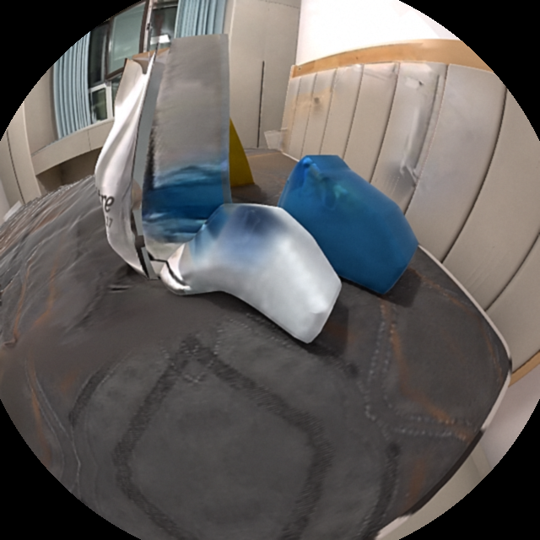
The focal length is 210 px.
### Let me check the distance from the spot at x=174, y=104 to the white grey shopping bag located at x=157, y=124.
2.8cm

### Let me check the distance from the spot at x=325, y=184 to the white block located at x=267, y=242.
12.7cm

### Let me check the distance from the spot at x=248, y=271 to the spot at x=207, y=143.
14.3cm

